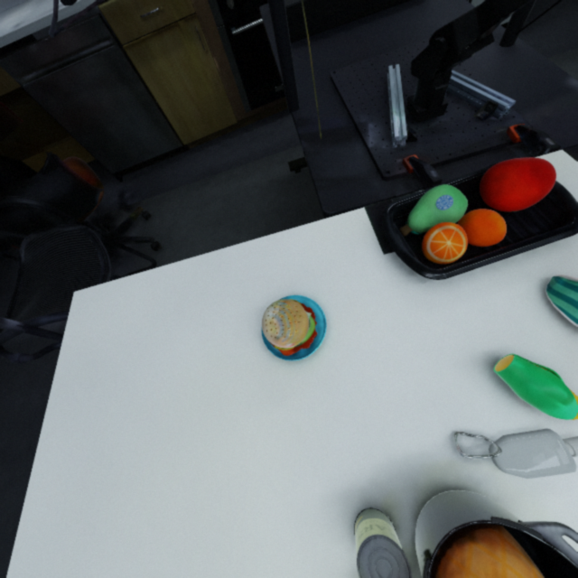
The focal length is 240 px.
Now determine: the large red plush at (534, 176) or the black office chair at (58, 254), which is farther from the camera?
Answer: The black office chair.
Which of these two is further from the camera: the tin can at (381, 563), point (421, 58)?
Answer: Point (421, 58).
Would you say point (364, 264) is behind point (321, 466), depth-wise, from the camera's view?
Answer: Yes.
quick check: the orange plush at (478, 226) or point (457, 75) closer to cam?
Answer: The orange plush at (478, 226).
Can you tell how far the toy hamburger at (290, 321) is from the camera?
Answer: About 30.2 cm.
Along the viewing direction, how far away is point (85, 412)?
Answer: About 38.0 cm.
Range to point (569, 426)?
Answer: About 26.0 cm.
